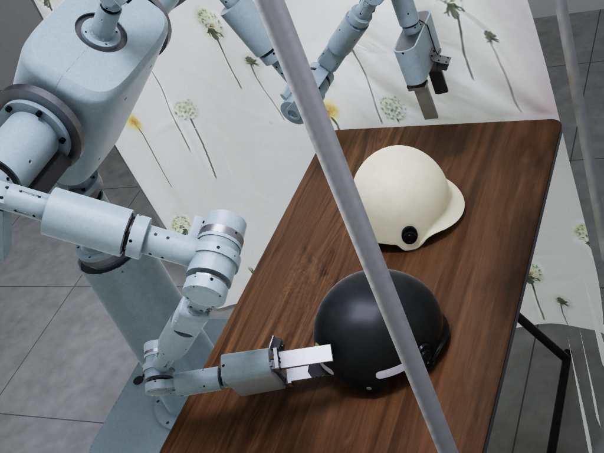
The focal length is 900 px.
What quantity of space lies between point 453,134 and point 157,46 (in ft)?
2.58

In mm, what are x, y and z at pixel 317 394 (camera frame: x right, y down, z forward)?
(28, 303, 1618)

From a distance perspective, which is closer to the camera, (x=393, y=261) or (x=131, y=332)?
(x=393, y=261)

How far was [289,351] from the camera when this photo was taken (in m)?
1.53

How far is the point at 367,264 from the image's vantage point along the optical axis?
0.95 meters

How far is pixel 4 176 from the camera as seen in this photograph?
1.39 m

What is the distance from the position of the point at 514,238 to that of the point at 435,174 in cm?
20.1

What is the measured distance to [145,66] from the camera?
1583 millimetres

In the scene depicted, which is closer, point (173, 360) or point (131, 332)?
point (173, 360)

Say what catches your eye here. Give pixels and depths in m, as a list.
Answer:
- cream helmet (423, 206): 1.784 m

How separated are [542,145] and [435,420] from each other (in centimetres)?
99.3

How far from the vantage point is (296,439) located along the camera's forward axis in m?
1.56

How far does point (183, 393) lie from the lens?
5.177 ft

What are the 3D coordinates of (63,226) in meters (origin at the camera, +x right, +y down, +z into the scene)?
(-0.347, 0.000, 1.310)

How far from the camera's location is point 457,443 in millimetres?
1439

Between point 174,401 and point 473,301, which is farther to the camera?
point 174,401

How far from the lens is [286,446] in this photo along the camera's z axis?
155.2 centimetres

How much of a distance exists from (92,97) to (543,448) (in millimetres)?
1437
